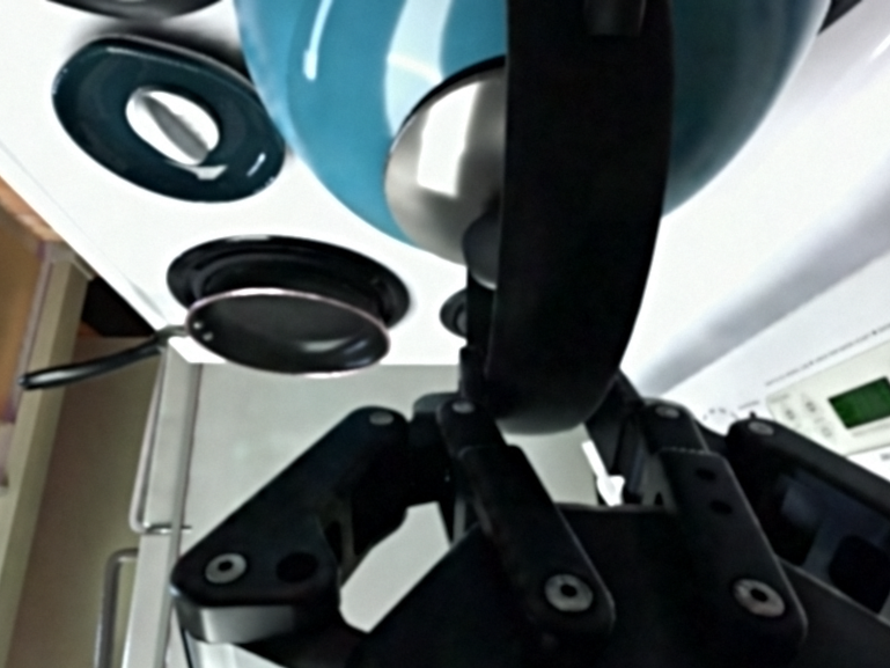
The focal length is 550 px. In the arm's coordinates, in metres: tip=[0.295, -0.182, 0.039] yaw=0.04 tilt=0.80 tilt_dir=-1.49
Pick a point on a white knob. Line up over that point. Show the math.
White knob: pixel (183, 114)
Where the gripper would land: (521, 281)
Gap right in the image: about -0.173 m
Gap up in the image: about -0.100 m (as if seen from straight overhead; perspective puts the point's pixel above the landing spot)
Image right, in the arm's axes = (cos(yaw), sin(yaw)) = (cos(0.04), sin(0.04)) = (0.999, 0.040)
Image up, in the arm's axes = (-sin(yaw), cos(yaw)) = (-0.040, 0.999)
Move = gap right * image right + gap up * image up = -0.173 * (0.999, 0.040) + (-0.100) * (-0.040, 0.999) = (-0.169, -0.107) m
Target = tip + move = (0.295, -0.182) + (-0.169, -0.107) = (0.126, -0.289) m
Distance to move = sqrt((-0.169)^2 + (-0.107)^2) = 0.200 m
Lined up already (within 0.02 m)? 0.200 >= 0.02, so no
